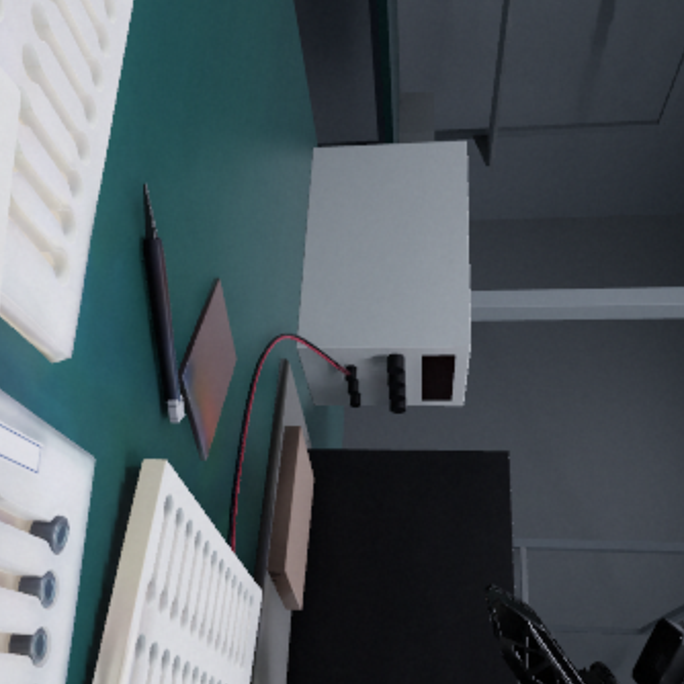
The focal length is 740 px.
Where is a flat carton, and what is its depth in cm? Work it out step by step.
Position in the image: (291, 484)
Edge pixels: (282, 605), (299, 425)
Size in pixels = √((299 - 282)² + (605 - 425)²) = 181 px
Physical size ≈ 14.7 cm
Depth = focal length · physical size / size in pixels = 740 · 14.7 / 181 = 60.1 cm
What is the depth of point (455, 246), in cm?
73.1
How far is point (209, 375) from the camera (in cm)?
40.9
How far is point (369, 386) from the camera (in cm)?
77.4
